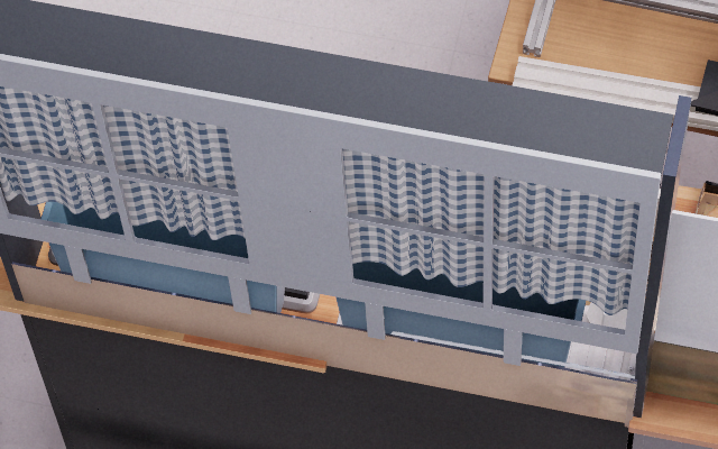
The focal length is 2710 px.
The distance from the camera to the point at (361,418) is two hundred ninety-five centimetres.
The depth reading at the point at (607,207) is two hundred forty-two centimetres.
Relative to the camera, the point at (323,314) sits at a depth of two hundred eighty-six centimetres.
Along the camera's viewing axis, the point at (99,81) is two hundred forty centimetres out.
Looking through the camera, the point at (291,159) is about two hundred forty-five centimetres away.
